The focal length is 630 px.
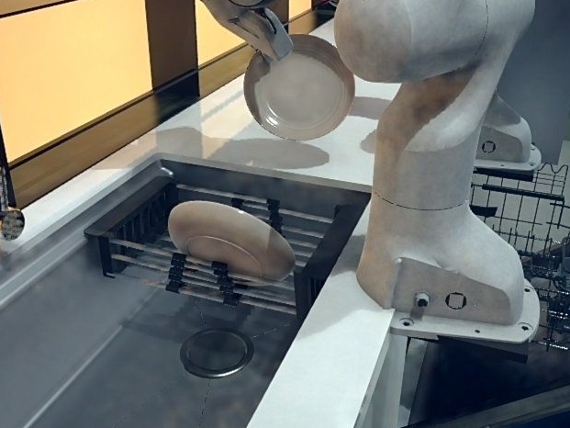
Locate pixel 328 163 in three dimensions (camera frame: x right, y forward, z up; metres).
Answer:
(0.075, 1.104, 0.087)

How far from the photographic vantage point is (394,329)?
0.715 meters

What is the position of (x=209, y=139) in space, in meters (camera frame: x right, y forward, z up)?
(-0.143, 1.203, 0.142)

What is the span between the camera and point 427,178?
0.666 m

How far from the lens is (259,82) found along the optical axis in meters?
1.092

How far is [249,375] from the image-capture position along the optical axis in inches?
38.28

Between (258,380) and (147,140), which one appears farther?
(147,140)

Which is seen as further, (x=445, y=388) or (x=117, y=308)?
(x=445, y=388)

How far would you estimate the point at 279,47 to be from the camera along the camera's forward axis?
3.198ft

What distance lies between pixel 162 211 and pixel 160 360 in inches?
10.10

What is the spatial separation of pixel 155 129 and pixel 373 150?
429 millimetres

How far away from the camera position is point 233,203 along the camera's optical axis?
1085mm

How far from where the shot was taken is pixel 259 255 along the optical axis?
0.843 meters

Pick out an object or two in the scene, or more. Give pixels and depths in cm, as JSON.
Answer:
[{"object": "dish rack", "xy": [348, 219], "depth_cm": 96.9}, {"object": "dishwasher rack", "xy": [567, 280], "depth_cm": 135.1}, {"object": "drain strainer lid", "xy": [228, 349], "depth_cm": 101.8}]

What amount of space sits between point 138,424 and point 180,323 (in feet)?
0.734

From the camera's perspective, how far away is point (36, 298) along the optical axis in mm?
858

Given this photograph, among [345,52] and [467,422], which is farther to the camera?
[467,422]

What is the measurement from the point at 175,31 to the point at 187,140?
0.326 m
